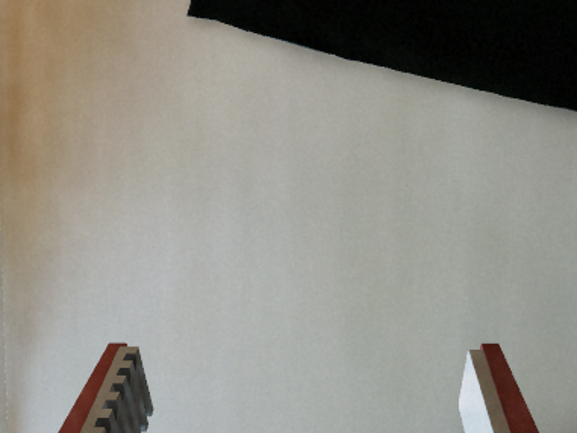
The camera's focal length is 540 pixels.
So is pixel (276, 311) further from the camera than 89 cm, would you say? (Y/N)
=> N
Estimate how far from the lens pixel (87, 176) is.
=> about 51.3 cm
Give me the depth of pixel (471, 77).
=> about 28.2 cm
